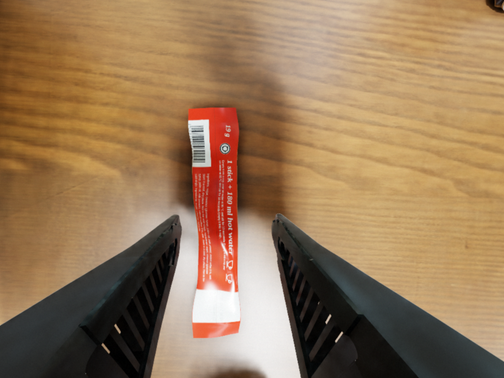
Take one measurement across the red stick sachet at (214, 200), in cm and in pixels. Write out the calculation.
Real size ≈ 15.3 cm
Endpoints: (213, 107), (217, 337)
Size in pixels = √((217 − 213)² + (337 − 107)²) = 230 px
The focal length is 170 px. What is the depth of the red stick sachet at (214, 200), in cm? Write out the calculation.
Distance = focal length × real size ÷ size in pixels = 170 × 15.3 ÷ 230 = 11.3 cm
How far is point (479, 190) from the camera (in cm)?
12.6
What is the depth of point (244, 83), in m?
0.118
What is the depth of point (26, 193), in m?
0.115
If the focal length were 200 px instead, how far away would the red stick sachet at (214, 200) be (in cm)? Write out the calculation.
Distance = focal length × real size ÷ size in pixels = 200 × 15.3 ÷ 230 = 13.3 cm
